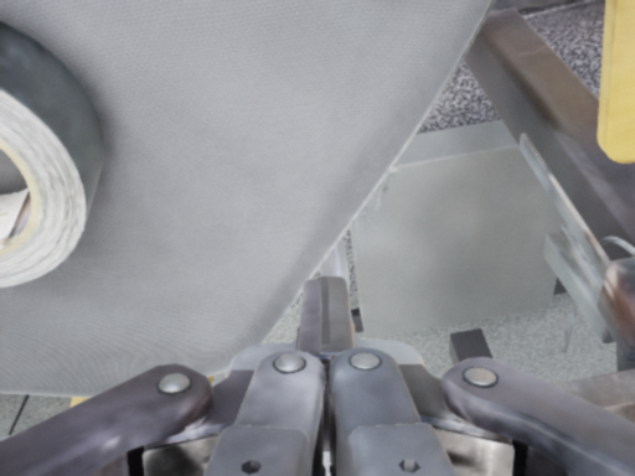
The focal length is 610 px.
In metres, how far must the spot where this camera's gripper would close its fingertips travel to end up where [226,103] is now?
0.177

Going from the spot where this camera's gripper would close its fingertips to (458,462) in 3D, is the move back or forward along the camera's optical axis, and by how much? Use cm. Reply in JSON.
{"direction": "back", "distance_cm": 5.3}

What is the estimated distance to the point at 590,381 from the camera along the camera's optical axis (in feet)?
1.325

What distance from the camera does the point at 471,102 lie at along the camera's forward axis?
1.196 meters

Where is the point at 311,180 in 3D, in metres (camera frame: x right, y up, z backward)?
(-0.003, 0.031, -0.326)

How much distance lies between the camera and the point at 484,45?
35.02 inches

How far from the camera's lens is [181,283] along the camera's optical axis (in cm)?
37.1

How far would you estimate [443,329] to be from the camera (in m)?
1.679

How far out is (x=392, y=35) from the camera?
273 millimetres

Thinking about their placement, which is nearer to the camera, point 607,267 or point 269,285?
point 269,285

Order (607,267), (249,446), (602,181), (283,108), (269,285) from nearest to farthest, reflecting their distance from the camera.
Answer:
(249,446) → (283,108) → (269,285) → (607,267) → (602,181)

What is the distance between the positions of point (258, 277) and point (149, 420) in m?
0.282

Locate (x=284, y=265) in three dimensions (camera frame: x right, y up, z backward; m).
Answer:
(-0.020, -0.017, -0.366)

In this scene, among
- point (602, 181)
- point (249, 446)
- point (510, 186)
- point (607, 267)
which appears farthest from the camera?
point (510, 186)

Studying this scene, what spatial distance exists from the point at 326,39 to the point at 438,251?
41.82 inches

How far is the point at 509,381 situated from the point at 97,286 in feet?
1.045

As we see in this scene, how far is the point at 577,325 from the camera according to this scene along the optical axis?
5.669 ft

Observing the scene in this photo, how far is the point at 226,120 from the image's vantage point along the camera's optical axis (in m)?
0.303

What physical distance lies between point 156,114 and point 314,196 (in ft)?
0.305

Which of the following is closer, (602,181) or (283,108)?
(283,108)

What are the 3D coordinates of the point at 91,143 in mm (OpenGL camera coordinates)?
(-104, 44, -278)

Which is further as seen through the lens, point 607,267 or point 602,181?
point 602,181

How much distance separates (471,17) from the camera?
0.264 m

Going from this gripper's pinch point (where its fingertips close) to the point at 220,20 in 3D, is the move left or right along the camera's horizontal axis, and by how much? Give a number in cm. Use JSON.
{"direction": "left", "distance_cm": 4.5}

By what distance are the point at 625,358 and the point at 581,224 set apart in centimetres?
11.0

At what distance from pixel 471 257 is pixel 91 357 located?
103.5 centimetres

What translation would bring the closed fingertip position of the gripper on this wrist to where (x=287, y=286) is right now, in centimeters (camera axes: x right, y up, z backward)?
(-2.1, -1.2, -23.1)
